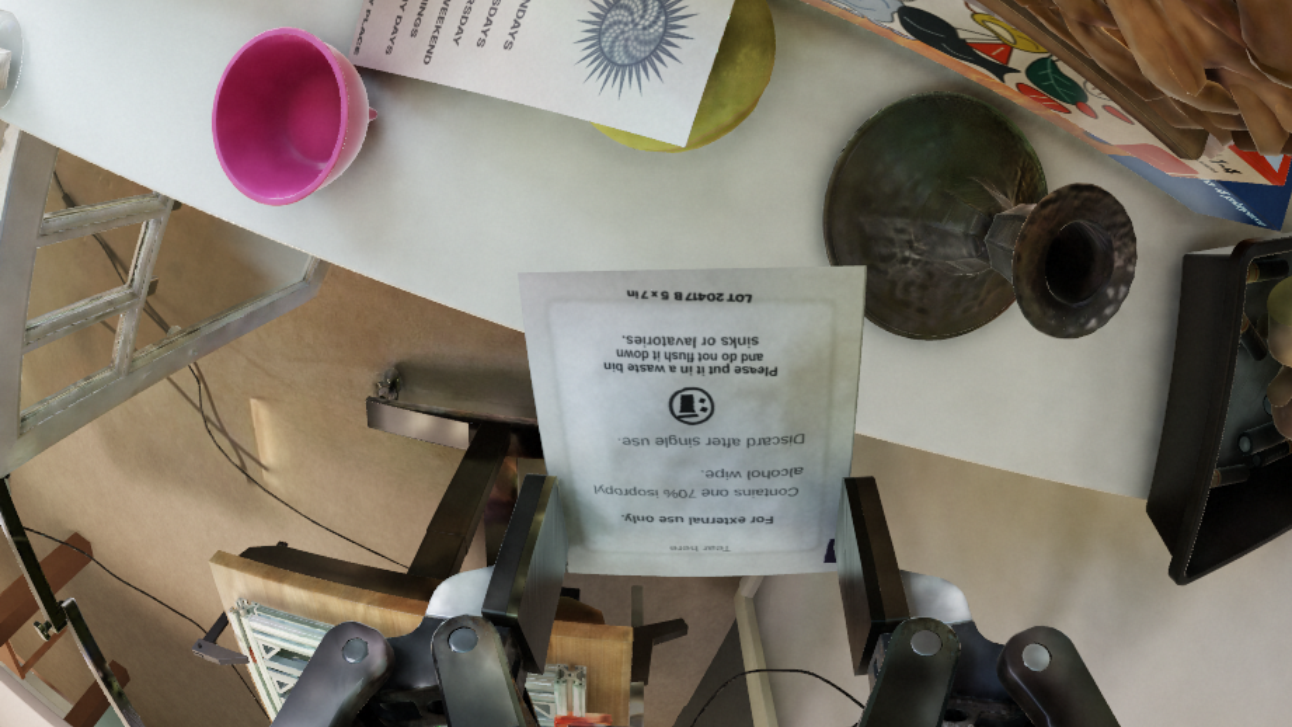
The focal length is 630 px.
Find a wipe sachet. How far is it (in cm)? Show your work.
Location: (734, 418)
Edge pixels: (538, 425), (855, 419)
Size in the image = √((855 - 538)² + (425 - 419)²) = 317 px
Real size ≈ 6.4 cm
Distance = focal length · real size / size in the image = 630 · 6.4 / 317 = 12.7 cm
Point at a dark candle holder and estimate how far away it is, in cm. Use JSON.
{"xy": [961, 247], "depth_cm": 19.3}
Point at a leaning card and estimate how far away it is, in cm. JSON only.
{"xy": [581, 13], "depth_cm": 15.2}
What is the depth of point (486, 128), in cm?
21.0
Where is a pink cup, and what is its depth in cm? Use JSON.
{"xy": [312, 108], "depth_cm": 19.8}
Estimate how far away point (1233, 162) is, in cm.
13.3
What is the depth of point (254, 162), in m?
0.185
